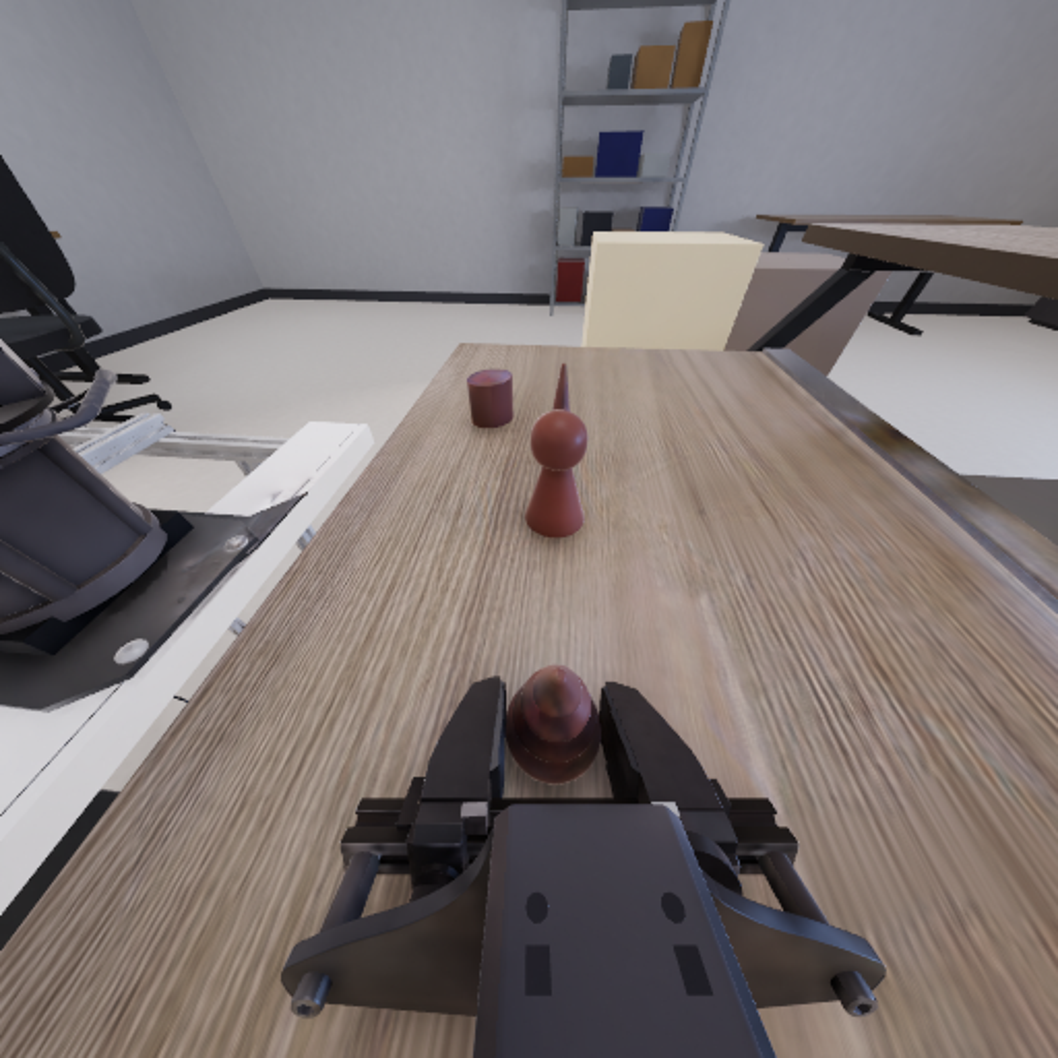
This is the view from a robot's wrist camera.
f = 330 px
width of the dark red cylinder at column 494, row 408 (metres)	0.04
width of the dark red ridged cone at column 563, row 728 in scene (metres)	0.03
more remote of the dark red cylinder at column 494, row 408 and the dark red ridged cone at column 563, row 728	dark red cylinder
